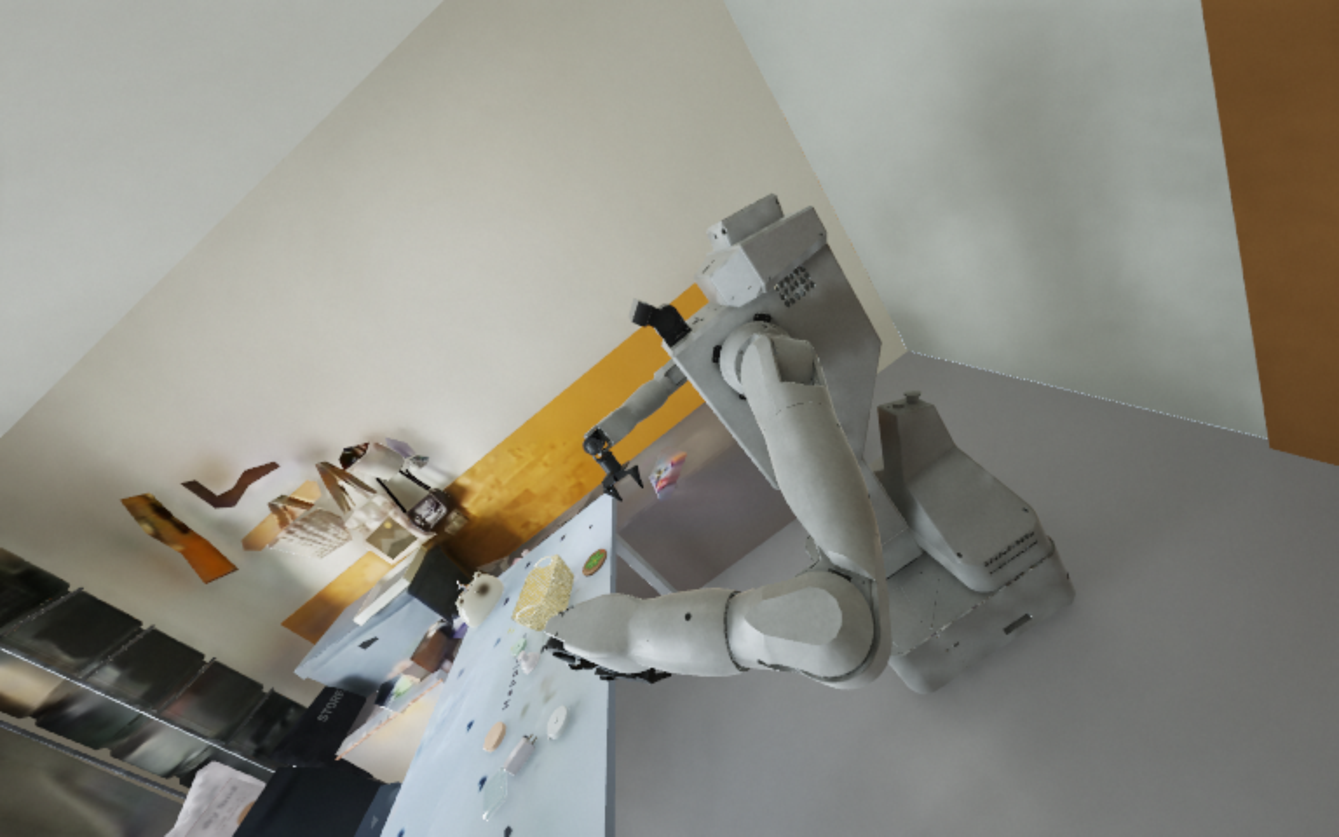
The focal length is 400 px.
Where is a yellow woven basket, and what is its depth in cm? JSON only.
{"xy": [544, 612], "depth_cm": 113.4}
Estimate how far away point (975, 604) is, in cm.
97.5
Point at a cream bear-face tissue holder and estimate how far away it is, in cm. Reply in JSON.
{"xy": [473, 607], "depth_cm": 144.2}
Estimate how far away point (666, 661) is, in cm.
53.1
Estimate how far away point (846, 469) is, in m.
0.527
